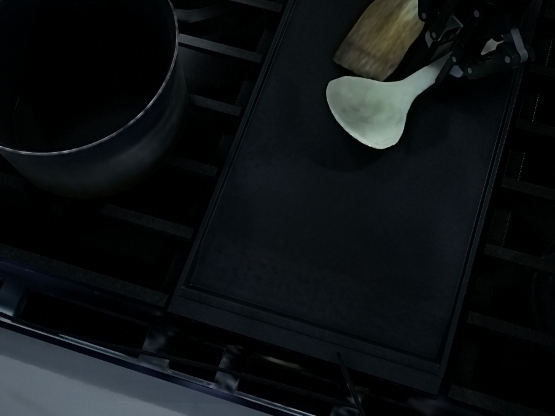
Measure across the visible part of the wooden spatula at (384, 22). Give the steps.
True size ≈ 5.6 cm
Edges: (366, 9), (412, 42)
Size in pixels = √((412 - 366)² + (42 - 9)²) = 57 px
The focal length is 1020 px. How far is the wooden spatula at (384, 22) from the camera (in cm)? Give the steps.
Distance = focal length · true size / size in pixels = 1020 · 5.6 / 57 = 100.2 cm
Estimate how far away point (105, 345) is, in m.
0.837
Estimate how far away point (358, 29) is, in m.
0.950
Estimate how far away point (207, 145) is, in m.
0.967
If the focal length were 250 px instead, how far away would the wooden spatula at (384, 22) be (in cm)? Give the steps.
Distance = focal length · true size / size in pixels = 250 · 5.6 / 57 = 24.6 cm
